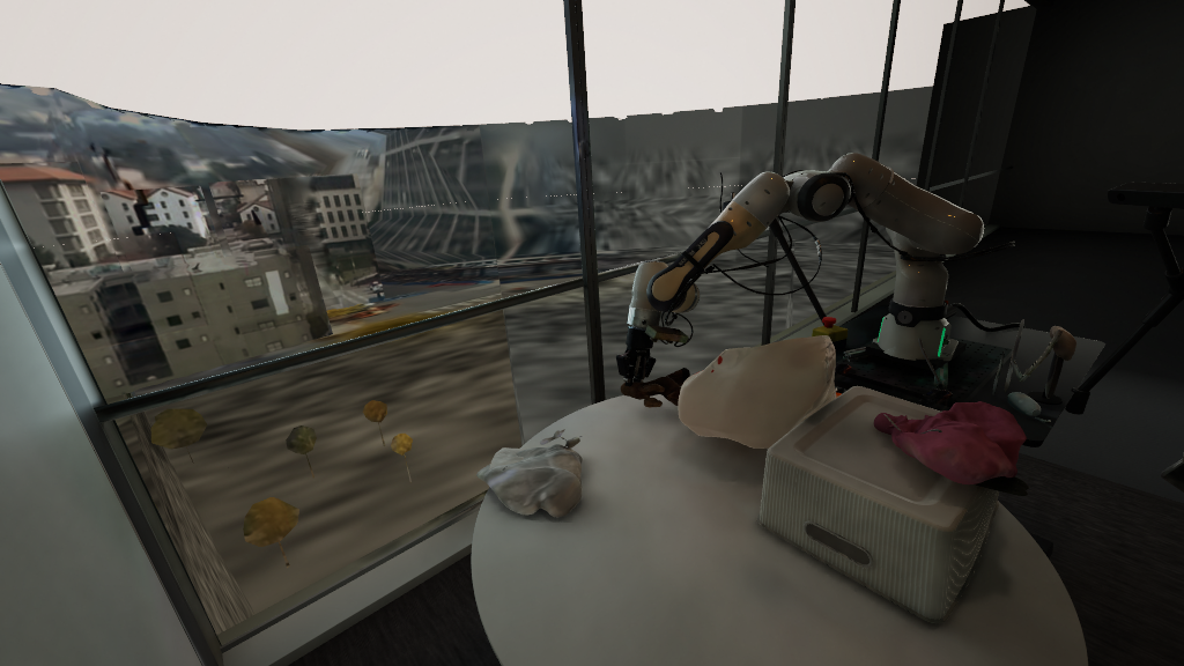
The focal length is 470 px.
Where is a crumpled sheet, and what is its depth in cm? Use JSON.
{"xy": [524, 486], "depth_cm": 96.6}
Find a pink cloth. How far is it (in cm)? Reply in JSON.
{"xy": [990, 431], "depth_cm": 75.5}
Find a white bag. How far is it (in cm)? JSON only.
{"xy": [793, 371], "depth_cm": 87.1}
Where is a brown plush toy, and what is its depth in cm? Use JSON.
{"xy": [664, 387], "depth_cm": 123.3}
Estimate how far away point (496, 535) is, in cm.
88.1
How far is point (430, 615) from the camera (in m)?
1.610
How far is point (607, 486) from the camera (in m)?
0.996
